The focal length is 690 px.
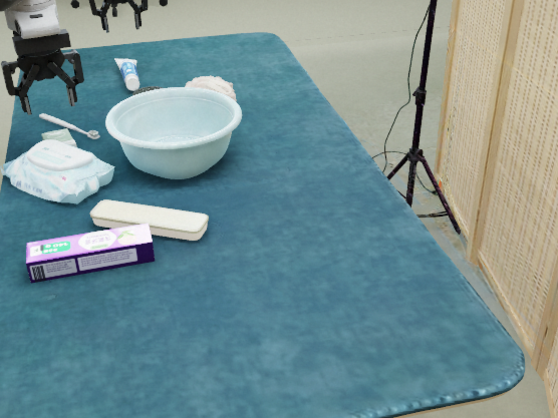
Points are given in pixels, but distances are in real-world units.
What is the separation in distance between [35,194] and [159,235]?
10.71 inches

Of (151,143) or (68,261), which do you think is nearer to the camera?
(68,261)

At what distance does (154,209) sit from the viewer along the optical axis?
1173 mm

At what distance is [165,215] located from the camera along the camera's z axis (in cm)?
115.8

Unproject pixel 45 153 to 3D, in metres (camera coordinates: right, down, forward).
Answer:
(-0.428, -0.101, 1.269)

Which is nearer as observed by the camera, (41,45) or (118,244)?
(118,244)

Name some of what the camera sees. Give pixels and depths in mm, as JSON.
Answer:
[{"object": "purple toothpaste box", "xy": [47, 255], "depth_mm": 1045}, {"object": "wet wipes pack", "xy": [71, 167], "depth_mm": 1238}, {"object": "pale blue basin", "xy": [179, 137], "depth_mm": 1434}]

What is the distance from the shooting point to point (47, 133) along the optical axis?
1422 mm

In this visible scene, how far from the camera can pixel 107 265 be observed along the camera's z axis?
3.514 feet

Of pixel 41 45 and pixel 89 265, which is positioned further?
pixel 41 45

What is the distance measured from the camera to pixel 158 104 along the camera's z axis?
4.649 ft

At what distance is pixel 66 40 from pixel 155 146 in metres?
0.238

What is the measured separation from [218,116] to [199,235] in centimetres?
35.7

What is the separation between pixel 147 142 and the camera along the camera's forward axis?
1220 mm

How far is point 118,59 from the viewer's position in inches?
69.27

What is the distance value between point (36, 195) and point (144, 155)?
0.670 ft

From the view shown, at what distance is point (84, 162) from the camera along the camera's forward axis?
1252mm

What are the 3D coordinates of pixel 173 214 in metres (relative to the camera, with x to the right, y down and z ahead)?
(-0.178, 0.008, 1.160)
